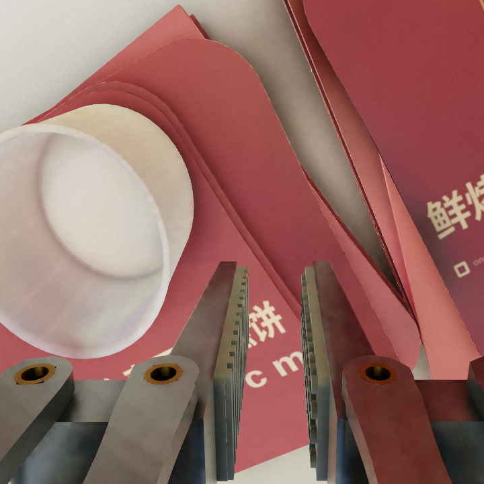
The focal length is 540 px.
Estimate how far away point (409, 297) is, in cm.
25.3
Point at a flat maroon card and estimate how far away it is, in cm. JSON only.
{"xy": [302, 232], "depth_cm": 23.7}
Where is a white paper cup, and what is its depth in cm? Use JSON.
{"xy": [81, 254], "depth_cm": 24.4}
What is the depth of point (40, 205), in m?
0.237
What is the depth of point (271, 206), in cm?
23.4
